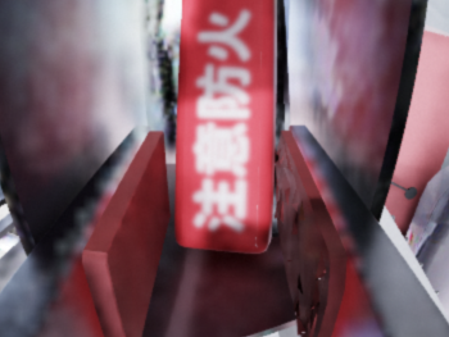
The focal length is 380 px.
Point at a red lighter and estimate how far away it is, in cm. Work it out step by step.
Position in the image: (217, 128)
Opposite edges: (178, 79), (277, 81)
Span in the image = √((277 - 178)² + (81 - 79)²) = 99 px
Physical span ≈ 2.1 cm
Distance from the camera = focal length × physical span / span in the image = 380 × 2.1 / 99 = 8.1 cm
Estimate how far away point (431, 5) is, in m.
0.832
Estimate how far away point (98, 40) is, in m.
0.066
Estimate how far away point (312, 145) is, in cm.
6.7
